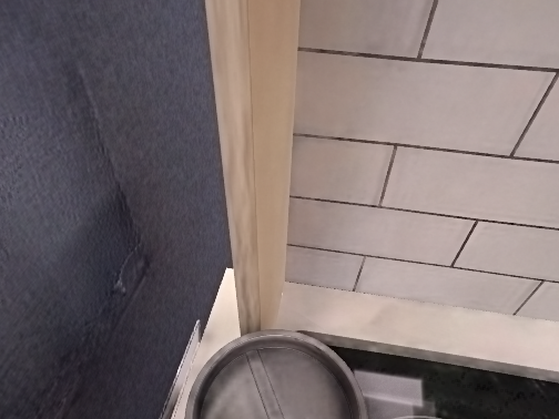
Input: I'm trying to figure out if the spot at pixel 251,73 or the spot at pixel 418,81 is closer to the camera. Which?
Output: spot at pixel 251,73
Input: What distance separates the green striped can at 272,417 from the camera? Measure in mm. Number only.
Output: 134
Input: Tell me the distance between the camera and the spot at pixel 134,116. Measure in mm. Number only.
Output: 407
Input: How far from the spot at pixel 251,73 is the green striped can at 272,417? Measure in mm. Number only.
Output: 119
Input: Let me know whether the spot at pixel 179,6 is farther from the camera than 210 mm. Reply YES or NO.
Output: YES
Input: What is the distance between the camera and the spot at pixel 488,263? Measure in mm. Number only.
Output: 207
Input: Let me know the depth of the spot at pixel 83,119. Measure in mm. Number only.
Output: 327
